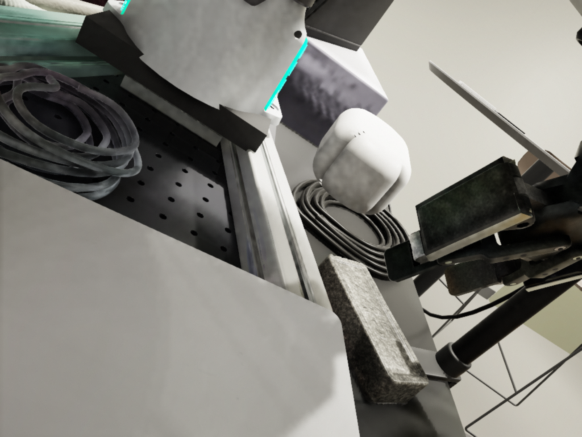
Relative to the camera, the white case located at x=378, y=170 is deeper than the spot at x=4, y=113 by 0.22 m.
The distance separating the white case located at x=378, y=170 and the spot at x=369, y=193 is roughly 0.03 m.
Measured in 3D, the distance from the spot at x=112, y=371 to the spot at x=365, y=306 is 0.24 m.
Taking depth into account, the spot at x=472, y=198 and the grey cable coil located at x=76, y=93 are 0.30 m apart.
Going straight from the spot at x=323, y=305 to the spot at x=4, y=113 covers 0.22 m.
